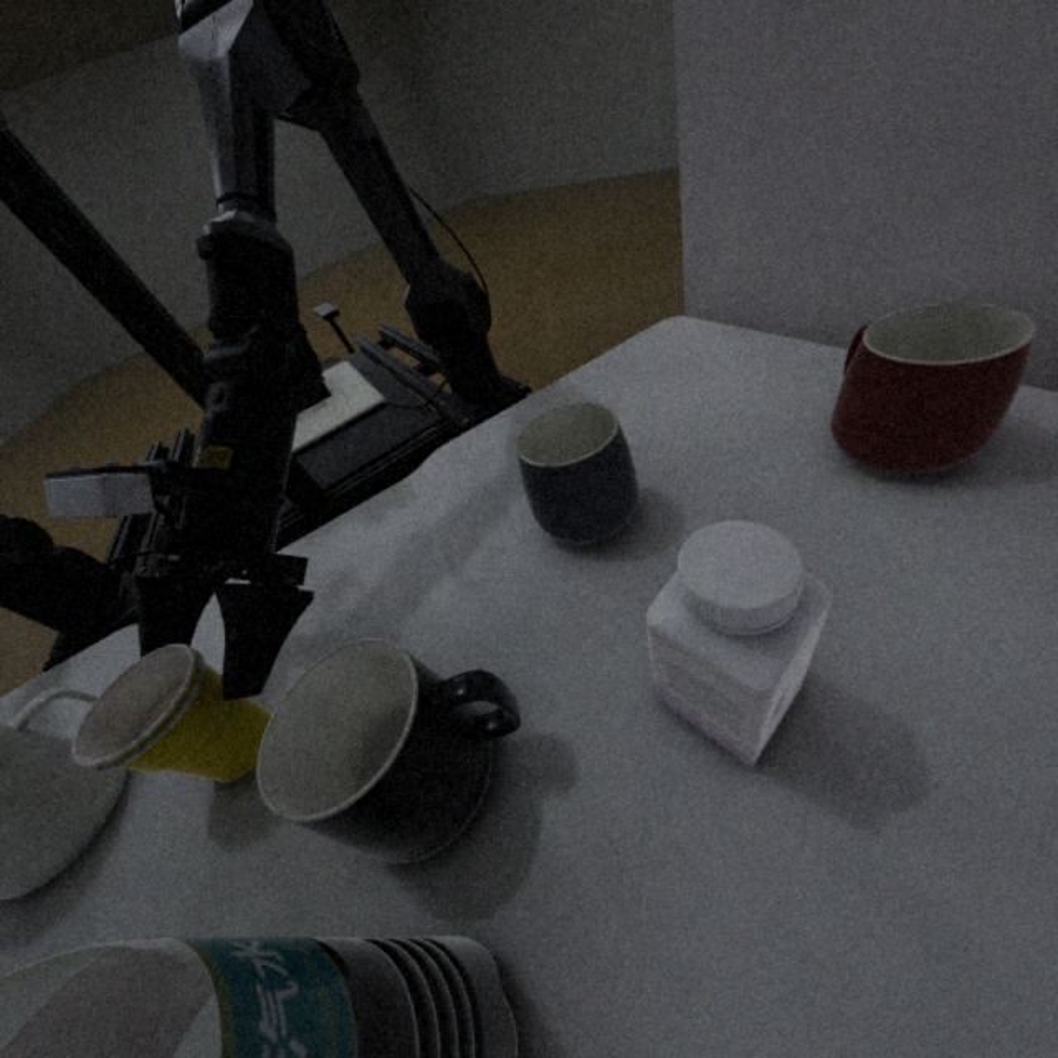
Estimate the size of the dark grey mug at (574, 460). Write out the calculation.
Actual span: about 11.3 cm
Endpoints: (561, 407), (595, 541)
Span in the image = sqrt((595 - 561)^2 + (541 - 407)^2) = 138 px
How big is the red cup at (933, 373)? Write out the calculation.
Actual span: about 11.5 cm
Endpoints: (908, 474), (951, 302)
Span in the image = sqrt((951 - 908)^2 + (474 - 302)^2) = 177 px
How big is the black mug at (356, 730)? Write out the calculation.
Actual span: about 12.0 cm
Endpoints: (284, 694), (484, 794)
Span in the image = sqrt((484 - 284)^2 + (794 - 694)^2) = 224 px
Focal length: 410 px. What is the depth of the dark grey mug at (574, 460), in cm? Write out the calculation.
Depth = focal length * actual span / span in the image = 410 * 11.3 / 138 = 33.6 cm
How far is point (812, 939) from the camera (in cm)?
16.5
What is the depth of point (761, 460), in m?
0.348
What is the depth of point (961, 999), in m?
0.145
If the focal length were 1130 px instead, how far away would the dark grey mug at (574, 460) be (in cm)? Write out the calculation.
Depth = focal length * actual span / span in the image = 1130 * 11.3 / 138 = 92.5 cm
